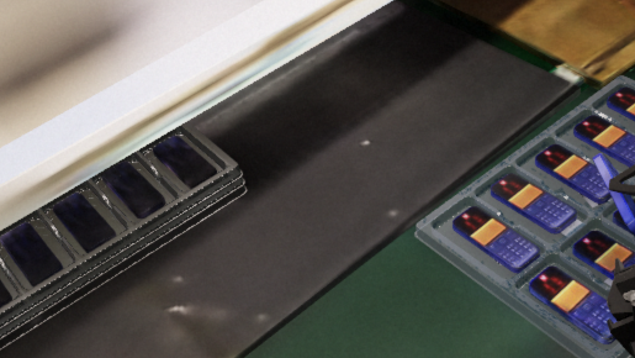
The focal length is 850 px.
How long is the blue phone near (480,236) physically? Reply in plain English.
The physical length of the blue phone near (480,236) comes to roughly 5.0 inches.
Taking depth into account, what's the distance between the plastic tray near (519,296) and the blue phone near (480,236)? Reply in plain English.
The distance separating the plastic tray near (519,296) and the blue phone near (480,236) is roughly 4.7 inches.
